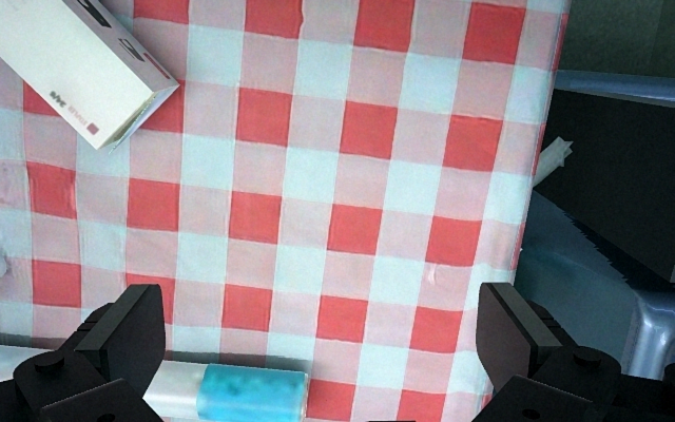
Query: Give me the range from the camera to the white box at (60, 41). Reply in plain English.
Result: From the viewpoint of this photo, the white box at (60, 41) is 13.6 in away.
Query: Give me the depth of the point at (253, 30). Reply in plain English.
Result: The depth of the point at (253, 30) is 15.9 in.
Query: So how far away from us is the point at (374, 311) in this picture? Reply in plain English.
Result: From the viewpoint of this photo, the point at (374, 311) is 18.2 in away.
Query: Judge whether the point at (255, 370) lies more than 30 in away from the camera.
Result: no
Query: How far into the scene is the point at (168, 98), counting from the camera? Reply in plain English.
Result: The range from the camera to the point at (168, 98) is 16.3 in.
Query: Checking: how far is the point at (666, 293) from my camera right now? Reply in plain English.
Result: Along the camera's viewing axis, the point at (666, 293) is 21.0 in out.
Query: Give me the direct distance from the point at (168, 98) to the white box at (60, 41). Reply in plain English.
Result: Taking depth into account, the point at (168, 98) and the white box at (60, 41) are 3.4 in apart.
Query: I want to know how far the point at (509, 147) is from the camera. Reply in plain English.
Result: The distance between the lens and the point at (509, 147) is 16.7 in.
